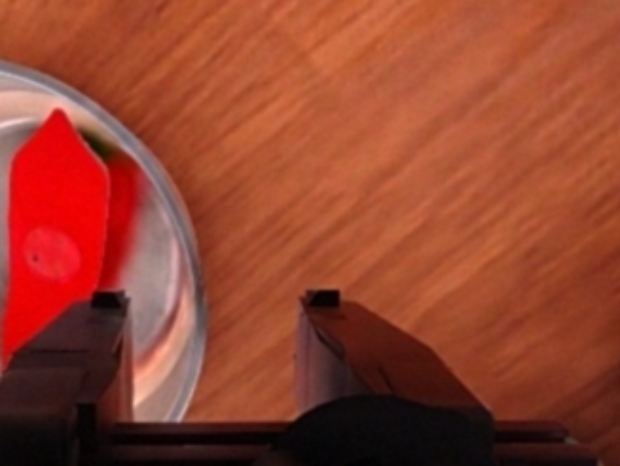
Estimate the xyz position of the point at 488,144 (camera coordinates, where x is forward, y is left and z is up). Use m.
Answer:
(0.184, -0.046, 0.024)

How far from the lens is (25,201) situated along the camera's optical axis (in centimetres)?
17.0

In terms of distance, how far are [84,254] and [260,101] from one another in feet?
0.222

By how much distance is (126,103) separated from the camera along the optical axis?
0.182 metres

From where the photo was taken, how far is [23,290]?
179 mm

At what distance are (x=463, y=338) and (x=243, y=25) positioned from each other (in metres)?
0.111

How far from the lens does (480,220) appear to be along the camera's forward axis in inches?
7.40

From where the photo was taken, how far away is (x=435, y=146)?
18.4 cm

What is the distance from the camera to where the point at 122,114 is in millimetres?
183

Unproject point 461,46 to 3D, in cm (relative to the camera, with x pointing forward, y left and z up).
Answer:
(17.8, -3.8, 5.0)

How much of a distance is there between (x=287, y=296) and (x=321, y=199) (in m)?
0.031

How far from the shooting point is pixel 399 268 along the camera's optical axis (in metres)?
0.191

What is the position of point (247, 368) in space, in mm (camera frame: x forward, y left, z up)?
(199, 21, -43)

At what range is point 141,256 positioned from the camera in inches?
7.50

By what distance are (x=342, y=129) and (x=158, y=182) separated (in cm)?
6.5

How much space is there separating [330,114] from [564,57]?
0.060 m

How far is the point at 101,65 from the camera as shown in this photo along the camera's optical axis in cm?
18.0
